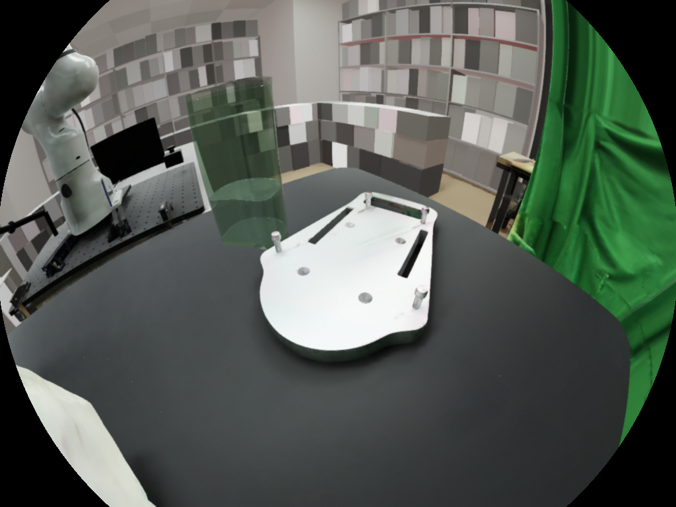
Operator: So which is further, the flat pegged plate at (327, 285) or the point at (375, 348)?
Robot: The flat pegged plate at (327, 285).
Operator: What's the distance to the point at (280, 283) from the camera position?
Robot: ~0.225 metres.
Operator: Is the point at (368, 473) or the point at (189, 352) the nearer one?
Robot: The point at (368, 473).
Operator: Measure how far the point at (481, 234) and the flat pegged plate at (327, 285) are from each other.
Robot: ~0.267 metres.
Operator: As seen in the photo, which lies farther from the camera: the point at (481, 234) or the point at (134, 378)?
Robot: The point at (481, 234).
